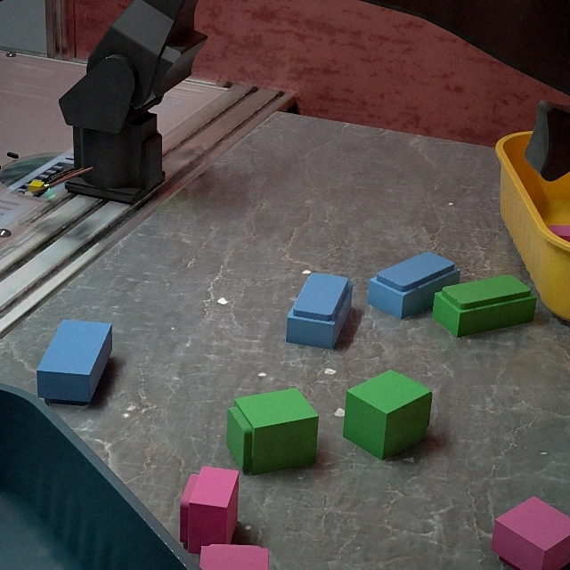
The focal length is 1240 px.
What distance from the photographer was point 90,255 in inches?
36.45

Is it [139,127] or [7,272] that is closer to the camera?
[7,272]

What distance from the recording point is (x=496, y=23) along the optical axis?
1.403 feet

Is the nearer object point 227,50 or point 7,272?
point 7,272

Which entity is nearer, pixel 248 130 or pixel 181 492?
pixel 181 492

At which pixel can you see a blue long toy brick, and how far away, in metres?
(391, 285), 0.859 metres

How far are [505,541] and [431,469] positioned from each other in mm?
87

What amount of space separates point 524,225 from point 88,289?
32.1cm

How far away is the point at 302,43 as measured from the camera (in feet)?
4.15

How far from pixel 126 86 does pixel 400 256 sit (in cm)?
24.8

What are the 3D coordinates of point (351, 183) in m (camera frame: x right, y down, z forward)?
(0.058, -0.088, 1.078)

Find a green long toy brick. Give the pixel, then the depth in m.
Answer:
(502, 300), 0.847 m

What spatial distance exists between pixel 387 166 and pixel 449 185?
0.07 meters

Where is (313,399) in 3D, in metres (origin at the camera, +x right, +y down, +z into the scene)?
(0.017, 0.070, 0.760)

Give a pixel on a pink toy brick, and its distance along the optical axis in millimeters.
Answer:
[213, 489], 620 millimeters

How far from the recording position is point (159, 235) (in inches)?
37.90

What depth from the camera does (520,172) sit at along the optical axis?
103.0 centimetres

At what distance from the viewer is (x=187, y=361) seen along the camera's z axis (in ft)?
2.60

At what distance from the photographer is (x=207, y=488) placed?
0.62 m

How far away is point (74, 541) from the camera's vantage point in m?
0.60
